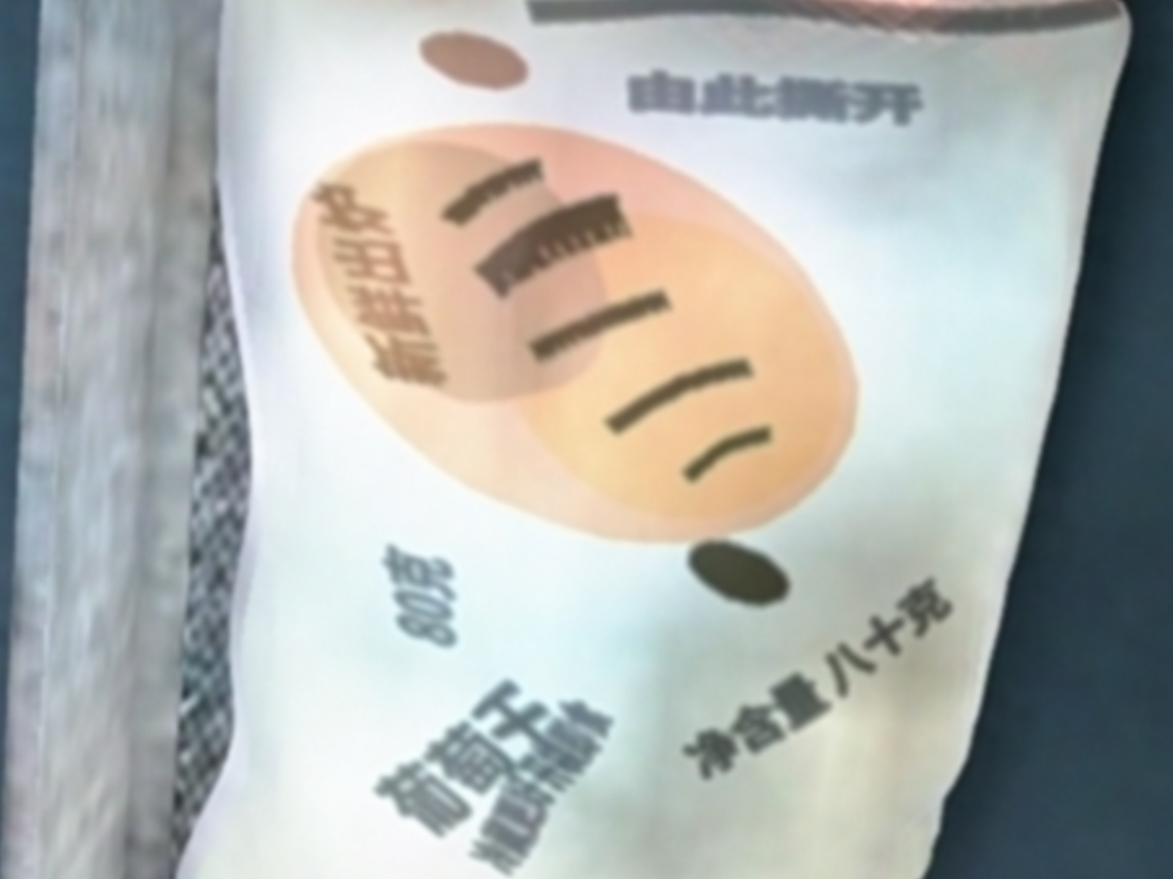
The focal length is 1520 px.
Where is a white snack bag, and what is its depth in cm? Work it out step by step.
Position in the image: (655, 602)
Endpoints: (236, 577), (998, 625)
Size in pixels = √((998 - 236)² + (625 - 577)²) = 764 px
True size ≈ 8.8 cm
Distance = focal length × true size / size in pixels = 1520 × 8.8 / 764 = 17.5 cm
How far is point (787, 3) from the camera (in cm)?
16.4
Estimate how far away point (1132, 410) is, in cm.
18.8
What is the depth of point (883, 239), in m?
0.160
